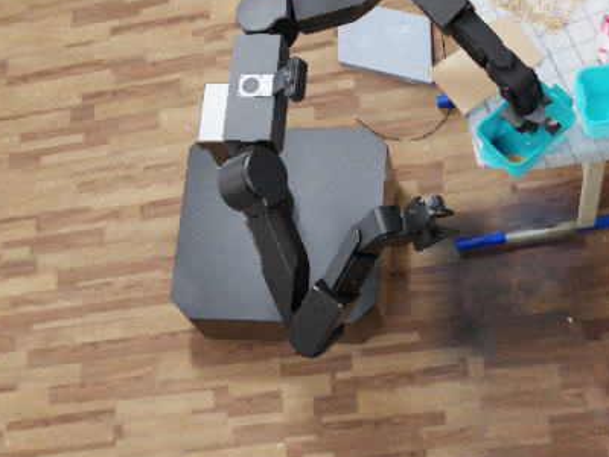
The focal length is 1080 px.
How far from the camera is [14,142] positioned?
3720mm

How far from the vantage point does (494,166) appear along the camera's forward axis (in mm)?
2453

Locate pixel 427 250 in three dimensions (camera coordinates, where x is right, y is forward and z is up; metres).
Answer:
(0.372, 3.298, -0.068)

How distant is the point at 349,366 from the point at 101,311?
824 mm

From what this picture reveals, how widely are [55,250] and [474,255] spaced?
4.441ft

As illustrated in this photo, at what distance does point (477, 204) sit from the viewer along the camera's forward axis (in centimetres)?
332.4

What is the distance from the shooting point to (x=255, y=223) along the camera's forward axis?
7.769 feet

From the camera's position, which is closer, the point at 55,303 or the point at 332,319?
the point at 332,319

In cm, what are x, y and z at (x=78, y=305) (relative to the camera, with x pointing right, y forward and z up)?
(-72.5, 344.5, -24.6)

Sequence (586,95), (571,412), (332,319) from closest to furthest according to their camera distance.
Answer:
(332,319) < (586,95) < (571,412)

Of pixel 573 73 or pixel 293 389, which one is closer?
pixel 573 73

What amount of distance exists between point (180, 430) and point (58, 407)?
0.408 m

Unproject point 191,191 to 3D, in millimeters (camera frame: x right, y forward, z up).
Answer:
(-340, 3249, 111)

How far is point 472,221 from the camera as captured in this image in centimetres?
330.6

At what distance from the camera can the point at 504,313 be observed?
10.438ft

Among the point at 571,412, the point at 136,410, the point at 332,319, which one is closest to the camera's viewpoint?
the point at 332,319

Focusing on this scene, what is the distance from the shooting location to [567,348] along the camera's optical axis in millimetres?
3109

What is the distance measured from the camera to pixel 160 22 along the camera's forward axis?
3790 mm

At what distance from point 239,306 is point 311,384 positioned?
341 millimetres

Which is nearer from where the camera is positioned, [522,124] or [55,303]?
[522,124]

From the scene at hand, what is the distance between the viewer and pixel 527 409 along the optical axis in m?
3.064

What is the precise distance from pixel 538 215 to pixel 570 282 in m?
0.231

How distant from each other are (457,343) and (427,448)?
1.062 feet
